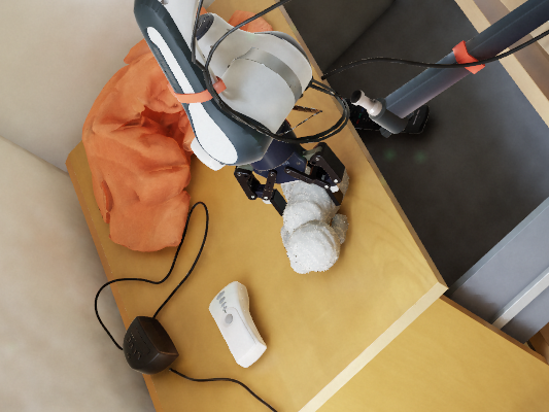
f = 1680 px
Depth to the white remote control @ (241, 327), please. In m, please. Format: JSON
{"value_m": 2.34}
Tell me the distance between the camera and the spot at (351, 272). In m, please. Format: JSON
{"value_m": 2.28}
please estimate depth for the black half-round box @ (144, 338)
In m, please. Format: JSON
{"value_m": 2.46}
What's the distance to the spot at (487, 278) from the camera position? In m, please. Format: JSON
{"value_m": 2.24}
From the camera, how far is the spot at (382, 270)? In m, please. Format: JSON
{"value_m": 2.25}
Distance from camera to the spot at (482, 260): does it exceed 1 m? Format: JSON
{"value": true}
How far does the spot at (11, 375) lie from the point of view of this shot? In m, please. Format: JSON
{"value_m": 2.28}
